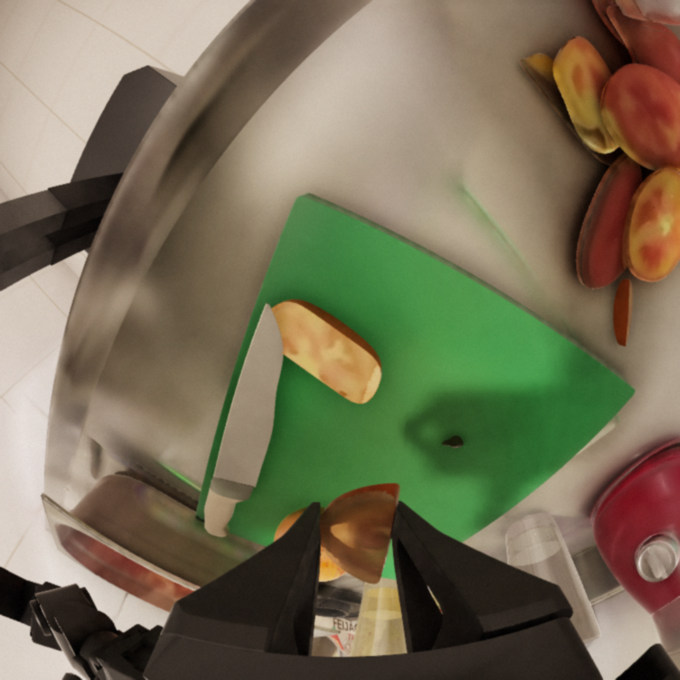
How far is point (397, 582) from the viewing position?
0.093 metres

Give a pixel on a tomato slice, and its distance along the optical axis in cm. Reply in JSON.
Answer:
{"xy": [360, 365], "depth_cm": 15.7}

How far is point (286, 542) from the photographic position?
74 millimetres

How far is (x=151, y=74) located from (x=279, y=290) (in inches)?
36.36

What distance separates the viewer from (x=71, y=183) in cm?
48.1

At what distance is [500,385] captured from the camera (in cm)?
17.6

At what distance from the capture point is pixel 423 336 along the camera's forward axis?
16.6 centimetres

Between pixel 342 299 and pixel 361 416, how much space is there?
75mm

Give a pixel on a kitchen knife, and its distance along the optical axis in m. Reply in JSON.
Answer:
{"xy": [258, 405], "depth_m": 0.185}

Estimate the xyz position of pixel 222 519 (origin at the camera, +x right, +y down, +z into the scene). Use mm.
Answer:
(-102, 156, 253)

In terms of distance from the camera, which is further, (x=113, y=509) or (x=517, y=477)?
(x=113, y=509)

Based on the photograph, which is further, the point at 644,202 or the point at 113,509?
the point at 113,509

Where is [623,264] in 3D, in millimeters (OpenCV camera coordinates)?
(163, -43, 142)

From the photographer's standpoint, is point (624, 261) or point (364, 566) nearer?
point (364, 566)

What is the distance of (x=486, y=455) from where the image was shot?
0.205 m

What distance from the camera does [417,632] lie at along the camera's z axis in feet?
0.236

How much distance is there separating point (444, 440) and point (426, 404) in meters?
0.034

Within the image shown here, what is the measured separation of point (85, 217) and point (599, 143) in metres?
0.780

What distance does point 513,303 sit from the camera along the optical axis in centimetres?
15.5
